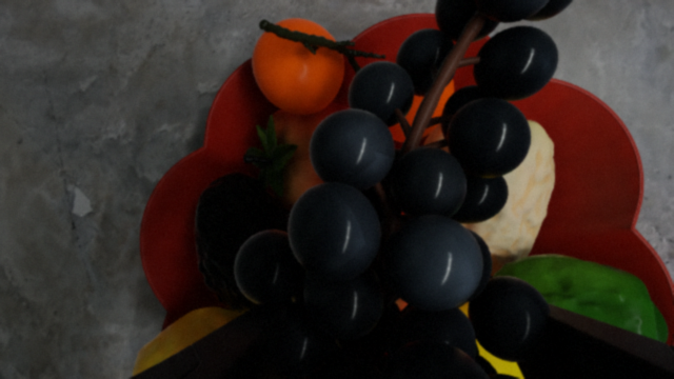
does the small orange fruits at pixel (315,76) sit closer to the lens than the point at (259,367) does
No.
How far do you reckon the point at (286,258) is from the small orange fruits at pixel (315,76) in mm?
97 mm.
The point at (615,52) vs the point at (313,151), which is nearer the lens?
The point at (313,151).
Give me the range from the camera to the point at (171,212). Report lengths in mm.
193 mm.
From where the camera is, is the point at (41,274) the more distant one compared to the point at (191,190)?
Yes.
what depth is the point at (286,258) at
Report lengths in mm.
81 mm.
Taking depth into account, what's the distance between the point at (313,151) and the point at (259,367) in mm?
41 mm.
